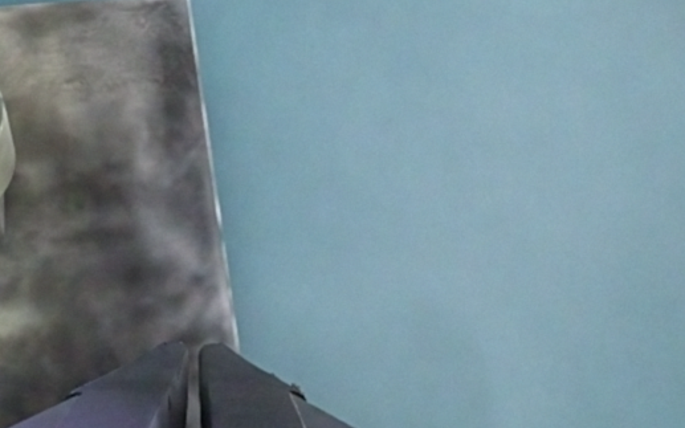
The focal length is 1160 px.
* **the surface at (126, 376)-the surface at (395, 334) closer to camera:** The surface at (126, 376).
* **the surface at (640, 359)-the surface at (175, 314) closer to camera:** The surface at (175, 314).
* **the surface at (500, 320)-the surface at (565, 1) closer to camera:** The surface at (500, 320).
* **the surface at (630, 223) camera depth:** 9.3 inches.
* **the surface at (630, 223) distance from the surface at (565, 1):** 2.4 inches.
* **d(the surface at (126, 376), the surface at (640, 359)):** 4.4 inches.
